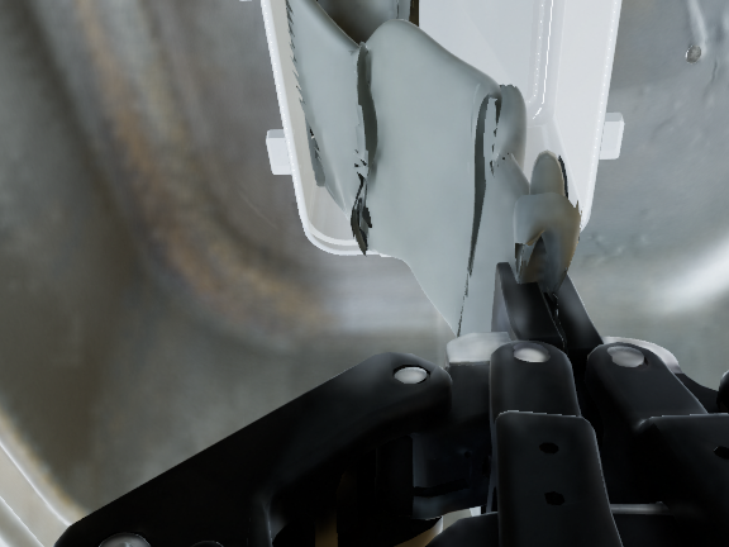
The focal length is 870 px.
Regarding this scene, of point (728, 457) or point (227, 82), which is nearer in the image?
point (728, 457)

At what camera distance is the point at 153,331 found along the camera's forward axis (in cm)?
44.6

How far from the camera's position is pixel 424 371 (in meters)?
0.12

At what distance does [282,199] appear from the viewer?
46.3 cm

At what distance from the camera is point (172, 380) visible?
446 mm

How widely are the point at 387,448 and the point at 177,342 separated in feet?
1.16

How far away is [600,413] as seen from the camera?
0.12 metres

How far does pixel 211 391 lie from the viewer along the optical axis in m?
0.46

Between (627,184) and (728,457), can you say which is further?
(627,184)

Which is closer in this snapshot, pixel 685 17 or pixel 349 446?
pixel 349 446

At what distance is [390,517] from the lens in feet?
0.42

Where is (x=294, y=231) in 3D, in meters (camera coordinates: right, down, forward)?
(-0.039, -0.023, 0.479)

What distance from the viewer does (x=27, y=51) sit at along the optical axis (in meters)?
0.34

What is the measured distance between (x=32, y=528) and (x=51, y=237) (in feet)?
0.39

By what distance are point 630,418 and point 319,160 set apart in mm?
278

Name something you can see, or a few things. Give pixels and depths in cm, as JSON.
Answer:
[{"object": "grey cloth", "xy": [406, 179], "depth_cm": 30.2}]

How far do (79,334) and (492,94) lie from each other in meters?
0.23

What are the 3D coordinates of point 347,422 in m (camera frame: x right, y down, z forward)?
(-0.002, 0.019, 0.110)
